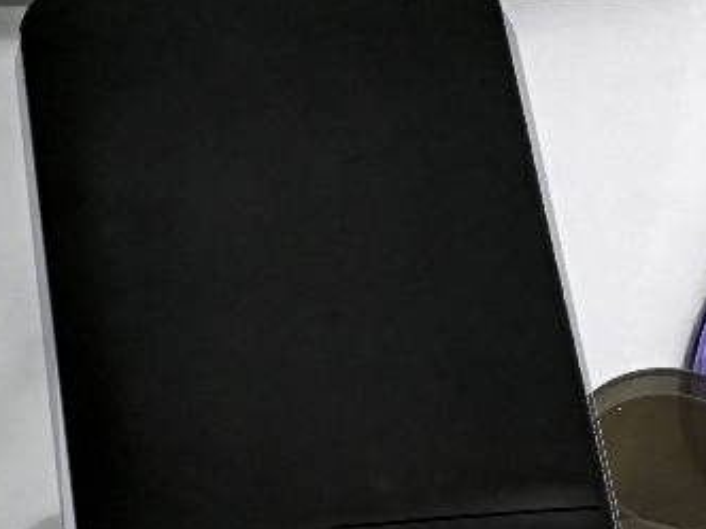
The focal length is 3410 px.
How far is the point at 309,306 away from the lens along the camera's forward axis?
83.7 centimetres

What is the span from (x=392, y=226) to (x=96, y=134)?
0.260 ft

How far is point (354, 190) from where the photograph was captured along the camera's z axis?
85.9cm

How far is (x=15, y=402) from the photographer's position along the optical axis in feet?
3.69

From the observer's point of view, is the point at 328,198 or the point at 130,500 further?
the point at 328,198

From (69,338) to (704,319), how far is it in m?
0.38

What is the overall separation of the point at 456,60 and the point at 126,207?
99 mm

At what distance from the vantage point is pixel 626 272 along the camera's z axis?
117.3cm

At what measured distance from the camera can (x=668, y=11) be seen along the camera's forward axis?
124.3cm

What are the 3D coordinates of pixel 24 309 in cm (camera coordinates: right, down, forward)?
(-11.1, 1.5, 114.8)

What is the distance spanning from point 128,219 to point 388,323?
0.07 meters

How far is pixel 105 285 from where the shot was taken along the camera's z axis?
0.84 metres

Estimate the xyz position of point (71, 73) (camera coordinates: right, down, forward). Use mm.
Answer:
(-72, -49, 876)

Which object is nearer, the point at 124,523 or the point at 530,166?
the point at 124,523

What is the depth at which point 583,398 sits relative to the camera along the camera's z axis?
2.723 ft

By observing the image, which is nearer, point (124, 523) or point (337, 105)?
point (124, 523)

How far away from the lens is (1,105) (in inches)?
47.21
